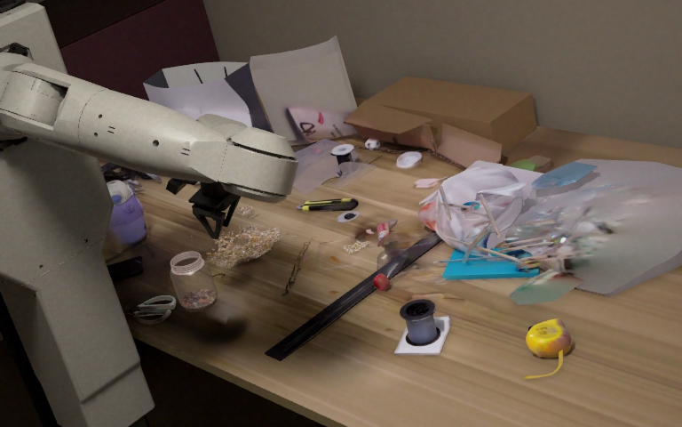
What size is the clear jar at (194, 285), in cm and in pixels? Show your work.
Real size ≈ 13.1 cm
Edges: (182, 252), (203, 310)
Apparent size = √((203 − 182)² + (310 − 252)²) = 62 px
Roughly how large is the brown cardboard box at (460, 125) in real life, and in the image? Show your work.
Real size ≈ 46.9 cm
Edges: (353, 111), (529, 134)
Apparent size = √((529 − 353)² + (134 − 111)²) = 177 px
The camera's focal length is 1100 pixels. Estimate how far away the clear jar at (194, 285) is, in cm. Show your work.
Depth = focal length × real size / apparent size = 1100 × 13.1 / 62 = 232.4 cm
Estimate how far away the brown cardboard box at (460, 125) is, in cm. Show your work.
Depth = focal length × real size / apparent size = 1100 × 46.9 / 177 = 291.5 cm
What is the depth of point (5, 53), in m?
1.930
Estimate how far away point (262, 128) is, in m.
2.755
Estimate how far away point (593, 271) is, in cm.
213.4
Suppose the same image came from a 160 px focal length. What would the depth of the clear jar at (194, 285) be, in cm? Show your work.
Depth = focal length × real size / apparent size = 160 × 13.1 / 62 = 33.8 cm
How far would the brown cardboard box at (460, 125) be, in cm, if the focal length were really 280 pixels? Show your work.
Depth = focal length × real size / apparent size = 280 × 46.9 / 177 = 74.2 cm
